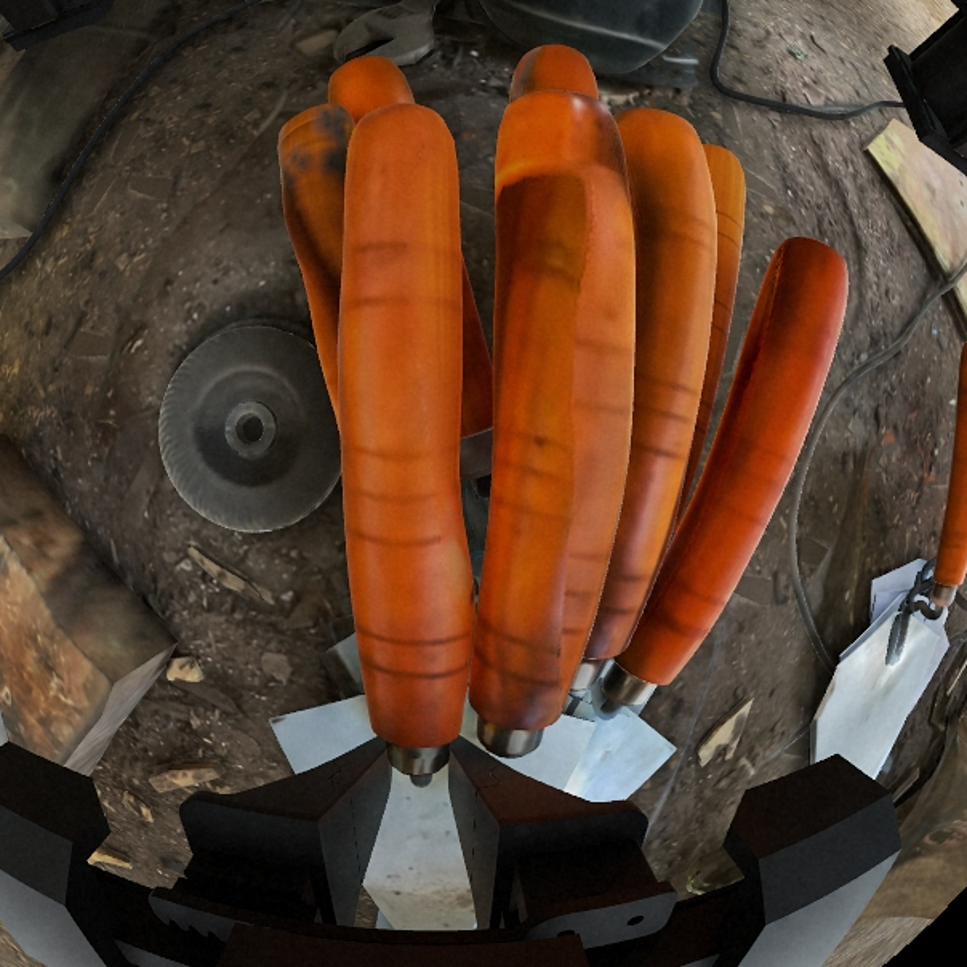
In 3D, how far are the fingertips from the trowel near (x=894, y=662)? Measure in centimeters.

The gap between the jaw tips and the trowel near (x=894, y=662) is about 32.3 cm.

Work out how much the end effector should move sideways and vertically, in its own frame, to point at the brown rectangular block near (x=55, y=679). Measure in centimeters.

To center the brown rectangular block near (x=55, y=679) on the tool axis, the gripper moves 16.4 cm to the left and 1.2 cm down.

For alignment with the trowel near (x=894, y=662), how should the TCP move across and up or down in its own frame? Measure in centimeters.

To center the trowel near (x=894, y=662) on the tool axis, the gripper moves 31.1 cm to the right and 5.8 cm down.

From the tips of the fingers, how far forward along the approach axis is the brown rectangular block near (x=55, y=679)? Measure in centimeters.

Along the tool axis, the brown rectangular block near (x=55, y=679) sits beyond the tool tip by 1.8 cm.

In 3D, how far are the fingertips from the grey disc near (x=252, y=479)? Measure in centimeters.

The gap from the gripper tips to the grey disc near (x=252, y=479) is around 13.7 cm.

